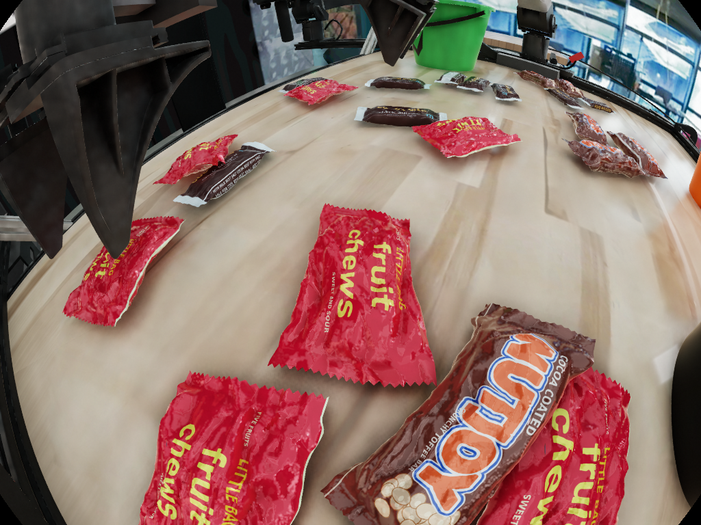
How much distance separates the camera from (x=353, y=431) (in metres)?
0.085

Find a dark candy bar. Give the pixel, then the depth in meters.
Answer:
(413,82), 0.296 meters

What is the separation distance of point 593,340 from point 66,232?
383 millimetres

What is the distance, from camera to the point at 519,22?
1.276ft

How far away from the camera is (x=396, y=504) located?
53 mm

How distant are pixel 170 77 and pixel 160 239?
89mm

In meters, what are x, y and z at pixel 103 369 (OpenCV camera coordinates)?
(-0.123, 0.053, 0.100)

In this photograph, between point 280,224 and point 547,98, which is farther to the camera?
point 547,98

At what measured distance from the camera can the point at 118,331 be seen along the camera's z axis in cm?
11.4

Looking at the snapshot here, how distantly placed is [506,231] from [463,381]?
0.098 meters

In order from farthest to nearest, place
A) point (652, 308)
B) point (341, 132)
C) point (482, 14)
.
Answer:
point (482, 14)
point (341, 132)
point (652, 308)

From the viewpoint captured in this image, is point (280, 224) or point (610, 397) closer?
point (610, 397)

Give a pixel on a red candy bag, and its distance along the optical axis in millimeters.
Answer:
(350, 322), 93 millimeters

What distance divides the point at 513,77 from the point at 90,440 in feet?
2.209

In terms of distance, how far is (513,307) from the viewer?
109 millimetres

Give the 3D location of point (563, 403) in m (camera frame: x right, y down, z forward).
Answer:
(0.069, 0.046, 0.068)

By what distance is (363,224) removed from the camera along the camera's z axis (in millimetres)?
124

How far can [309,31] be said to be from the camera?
0.635 m

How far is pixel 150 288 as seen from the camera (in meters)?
0.132

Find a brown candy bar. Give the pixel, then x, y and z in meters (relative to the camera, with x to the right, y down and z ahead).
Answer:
(424, 483), at (0.018, 0.054, 0.055)
